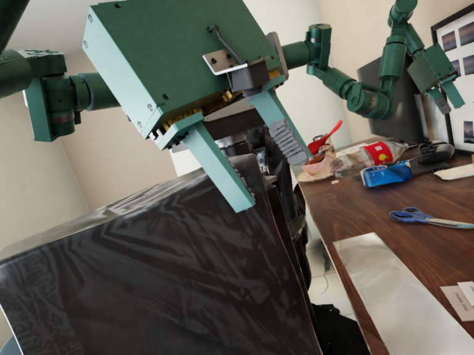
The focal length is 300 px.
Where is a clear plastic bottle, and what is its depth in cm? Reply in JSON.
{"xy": [390, 153], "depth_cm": 118.2}
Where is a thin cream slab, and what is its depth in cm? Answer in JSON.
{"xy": [445, 173], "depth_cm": 90.2}
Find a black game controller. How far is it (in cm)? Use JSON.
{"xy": [431, 158], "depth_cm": 102.7}
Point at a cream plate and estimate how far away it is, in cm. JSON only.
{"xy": [302, 179], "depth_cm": 139.6}
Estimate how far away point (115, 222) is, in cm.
31.8
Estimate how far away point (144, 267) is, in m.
0.33
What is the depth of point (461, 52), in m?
0.93
